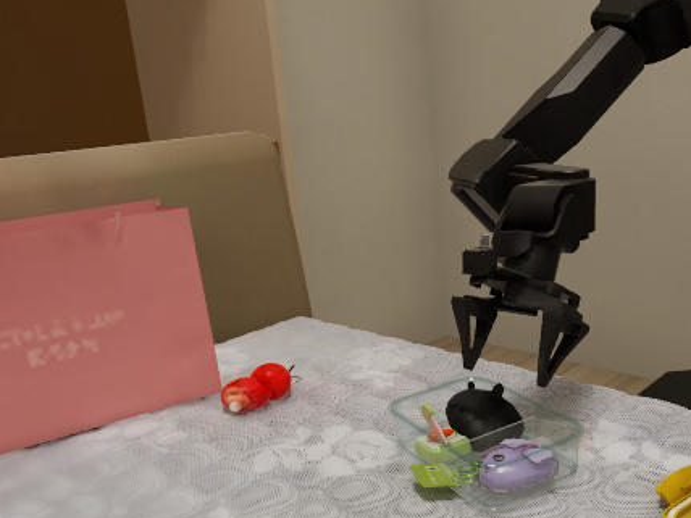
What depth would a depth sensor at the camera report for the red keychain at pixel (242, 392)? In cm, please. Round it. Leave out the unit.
90
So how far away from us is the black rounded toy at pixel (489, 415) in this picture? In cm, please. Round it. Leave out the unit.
72
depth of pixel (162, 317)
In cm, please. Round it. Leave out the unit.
93
